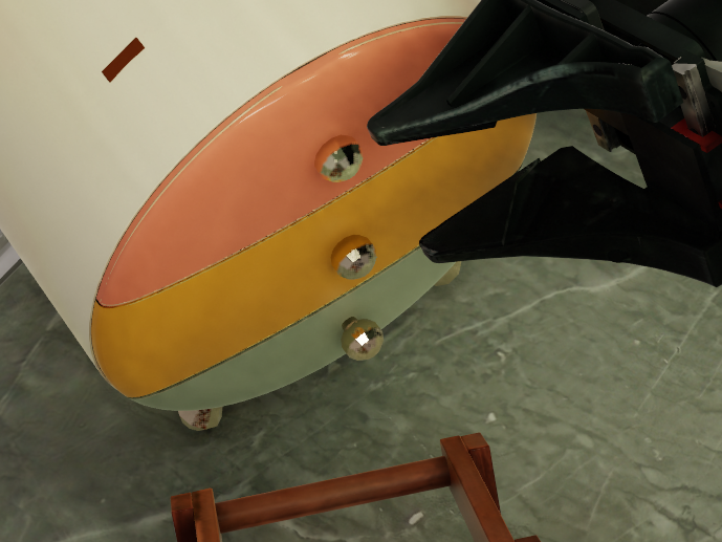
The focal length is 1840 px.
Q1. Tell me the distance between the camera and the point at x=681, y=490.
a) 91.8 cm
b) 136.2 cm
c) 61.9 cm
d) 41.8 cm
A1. a) 91.8 cm

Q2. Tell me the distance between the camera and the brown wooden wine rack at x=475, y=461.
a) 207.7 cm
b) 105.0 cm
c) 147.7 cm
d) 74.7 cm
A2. d) 74.7 cm

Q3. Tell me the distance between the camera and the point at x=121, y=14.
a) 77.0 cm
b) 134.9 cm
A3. a) 77.0 cm

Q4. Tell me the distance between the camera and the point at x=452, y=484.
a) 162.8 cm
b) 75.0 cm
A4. b) 75.0 cm

